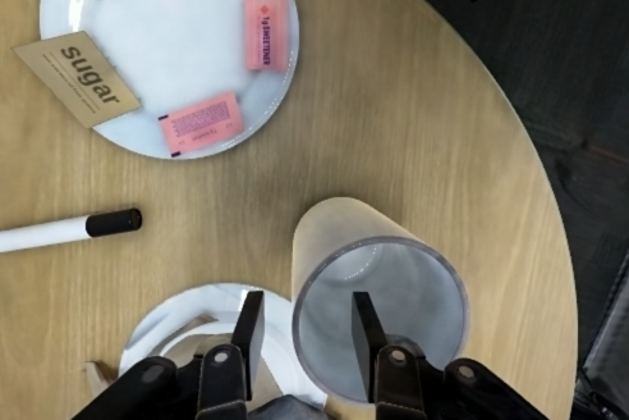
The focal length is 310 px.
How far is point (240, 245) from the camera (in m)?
0.266
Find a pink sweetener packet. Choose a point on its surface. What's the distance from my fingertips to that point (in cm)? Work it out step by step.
Where the fingertips would meet: at (307, 308), depth ≈ 14.2 cm
Pink sweetener packet: at (266, 46), depth ≈ 23.4 cm
Ahead = object depth - fingertip depth = 23.4 - 14.2 = 9.2 cm
Right of the fingertips ≈ -3.0 cm
Down from the fingertips ≈ -15.7 cm
Straight-line distance = sqrt(ahead^2 + right^2 + down^2) = sqrt(9.2^2 + (-3.0)^2 + (-15.7)^2) = 18.4 cm
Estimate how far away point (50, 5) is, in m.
0.223
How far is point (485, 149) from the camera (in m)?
0.270
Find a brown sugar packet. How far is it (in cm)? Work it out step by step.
Position in the image: (83, 73)
Edge pixels: (54, 95), (103, 54)
Apparent span = sqrt((103 - 54)^2 + (95 - 54)^2) = 64 px
Real span ≈ 4.6 cm
Depth = focal length * real span / apparent span = 310 * 4.6 / 64 = 22.3 cm
